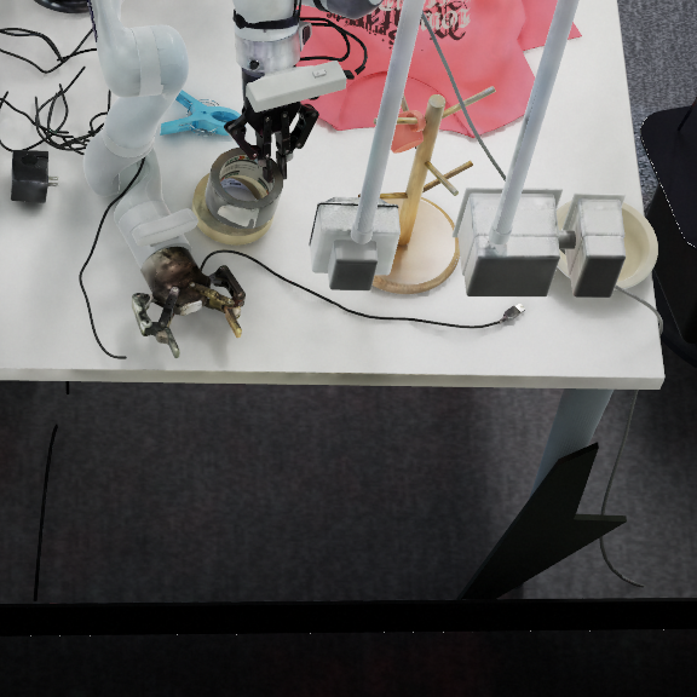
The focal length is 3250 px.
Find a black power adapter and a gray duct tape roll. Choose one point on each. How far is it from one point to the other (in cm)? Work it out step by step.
Black power adapter: at (23, 161), depth: about 451.2 cm
Gray duct tape roll: at (222, 202), depth: about 445.5 cm
Gap in the image plane: about 28.2 cm
Depth gap = 451.2 - 445.5 = 5.7 cm
Total distance = sqrt(gap in the image plane^2 + depth gap^2) = sqrt(28.2^2 + 5.7^2) = 28.8 cm
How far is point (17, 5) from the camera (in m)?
4.714
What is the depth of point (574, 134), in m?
4.696
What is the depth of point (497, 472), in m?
5.244
